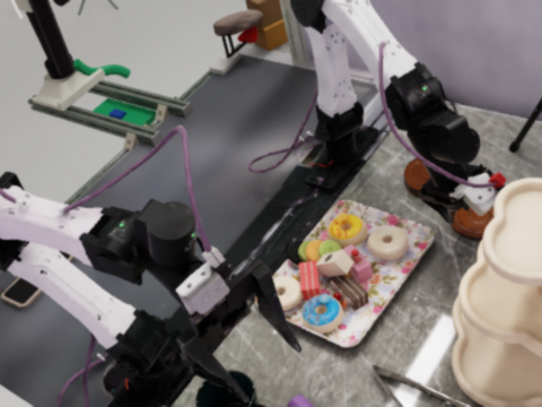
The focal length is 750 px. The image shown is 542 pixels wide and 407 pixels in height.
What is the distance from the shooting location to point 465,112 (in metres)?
1.603

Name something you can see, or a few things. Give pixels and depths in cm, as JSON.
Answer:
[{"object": "white donut", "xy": [392, 245], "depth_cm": 132.9}, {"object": "yellow donut", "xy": [340, 233], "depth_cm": 137.5}, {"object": "red striped cake slice", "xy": [304, 274], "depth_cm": 132.4}, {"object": "blue donut", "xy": [308, 315], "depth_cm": 125.1}]

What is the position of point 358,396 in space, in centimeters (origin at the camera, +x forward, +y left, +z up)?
(115.9, -13.5, -29.8)

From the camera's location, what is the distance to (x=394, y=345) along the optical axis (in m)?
1.213

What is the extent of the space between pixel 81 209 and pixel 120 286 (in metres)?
0.469

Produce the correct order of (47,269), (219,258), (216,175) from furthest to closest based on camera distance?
(216,175) > (47,269) > (219,258)

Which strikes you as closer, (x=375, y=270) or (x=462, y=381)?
(x=462, y=381)

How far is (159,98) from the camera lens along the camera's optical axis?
1.851m

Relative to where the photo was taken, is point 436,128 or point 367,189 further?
point 367,189

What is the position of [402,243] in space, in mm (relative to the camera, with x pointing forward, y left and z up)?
(1328, -233, -71)

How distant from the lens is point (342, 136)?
1468 millimetres

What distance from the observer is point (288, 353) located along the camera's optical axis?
124.5 cm

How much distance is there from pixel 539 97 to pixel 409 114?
514 millimetres

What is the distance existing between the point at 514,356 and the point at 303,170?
1.977 feet

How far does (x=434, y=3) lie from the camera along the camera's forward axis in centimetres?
153.8

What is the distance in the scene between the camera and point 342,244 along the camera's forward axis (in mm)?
1375

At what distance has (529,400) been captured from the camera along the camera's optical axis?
1071 millimetres

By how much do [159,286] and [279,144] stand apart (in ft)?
1.432
